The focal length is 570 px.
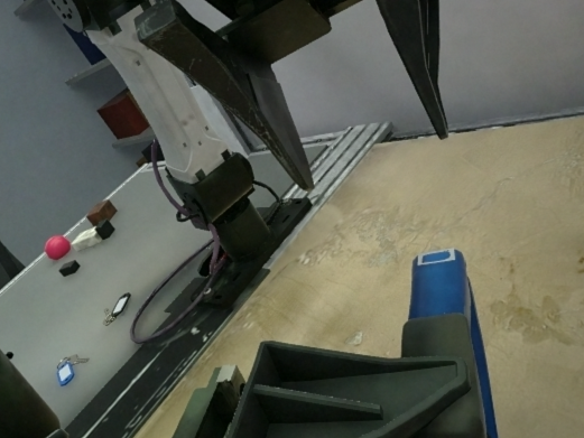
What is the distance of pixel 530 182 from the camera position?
589 mm

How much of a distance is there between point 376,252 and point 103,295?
0.481 meters

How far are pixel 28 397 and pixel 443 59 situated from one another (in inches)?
25.81

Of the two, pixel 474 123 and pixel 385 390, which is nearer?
pixel 385 390

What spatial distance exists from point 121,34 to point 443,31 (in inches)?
15.70

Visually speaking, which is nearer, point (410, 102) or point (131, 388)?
point (131, 388)

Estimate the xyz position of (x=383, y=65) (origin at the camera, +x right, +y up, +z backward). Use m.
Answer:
(0.126, 0.215, -0.801)

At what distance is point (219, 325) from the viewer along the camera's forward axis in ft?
2.137

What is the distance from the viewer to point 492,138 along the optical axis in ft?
2.267

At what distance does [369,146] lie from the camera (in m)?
0.834

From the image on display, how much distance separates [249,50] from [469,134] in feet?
1.583

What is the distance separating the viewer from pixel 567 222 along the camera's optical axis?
1.703 feet

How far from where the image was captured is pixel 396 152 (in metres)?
0.784

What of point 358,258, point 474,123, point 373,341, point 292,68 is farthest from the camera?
point 292,68

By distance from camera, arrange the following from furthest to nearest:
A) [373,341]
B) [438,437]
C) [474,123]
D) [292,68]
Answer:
[292,68]
[474,123]
[373,341]
[438,437]

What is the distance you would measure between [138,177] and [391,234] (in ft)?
2.854

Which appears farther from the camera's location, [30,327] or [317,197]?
[30,327]

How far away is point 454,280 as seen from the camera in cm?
28.0

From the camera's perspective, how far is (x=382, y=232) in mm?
647

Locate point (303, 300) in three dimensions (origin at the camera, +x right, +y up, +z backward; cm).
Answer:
(1.0, -8.7, -61.8)

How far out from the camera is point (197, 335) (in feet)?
2.154

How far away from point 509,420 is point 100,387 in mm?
472

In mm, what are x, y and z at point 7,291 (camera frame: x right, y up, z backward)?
(-601, -154, -1157)
